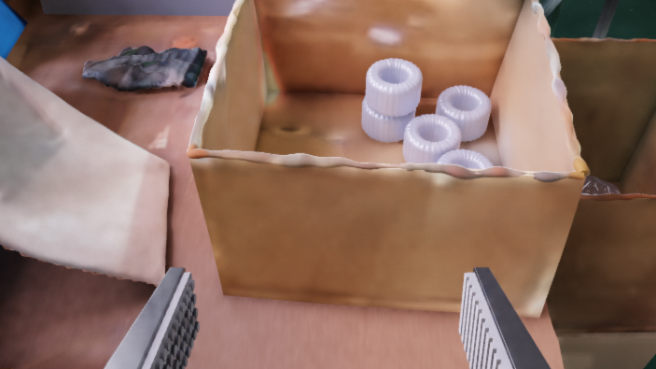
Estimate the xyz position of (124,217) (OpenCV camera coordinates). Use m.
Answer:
(-0.205, 0.033, 0.601)

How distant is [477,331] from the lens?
0.17m

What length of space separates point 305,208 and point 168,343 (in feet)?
1.10

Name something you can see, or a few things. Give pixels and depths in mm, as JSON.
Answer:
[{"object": "white ribbed ring", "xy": [404, 84], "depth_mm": 671}]

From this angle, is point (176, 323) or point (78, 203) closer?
point (176, 323)

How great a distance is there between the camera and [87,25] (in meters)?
0.92

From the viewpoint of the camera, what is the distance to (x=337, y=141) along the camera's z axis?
731mm

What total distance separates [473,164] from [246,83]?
26.8 centimetres

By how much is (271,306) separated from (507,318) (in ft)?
1.46

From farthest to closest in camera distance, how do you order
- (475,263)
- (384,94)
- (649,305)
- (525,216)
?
(649,305) → (384,94) → (475,263) → (525,216)

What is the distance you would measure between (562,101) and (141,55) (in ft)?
1.88

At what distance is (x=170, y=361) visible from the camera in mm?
155

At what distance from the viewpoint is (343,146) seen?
72.5cm

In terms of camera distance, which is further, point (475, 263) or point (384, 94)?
point (384, 94)

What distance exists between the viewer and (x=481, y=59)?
0.73 metres

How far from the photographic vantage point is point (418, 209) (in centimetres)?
47.4

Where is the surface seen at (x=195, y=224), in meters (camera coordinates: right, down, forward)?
(-0.145, 0.044, 0.653)

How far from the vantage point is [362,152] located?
0.72m
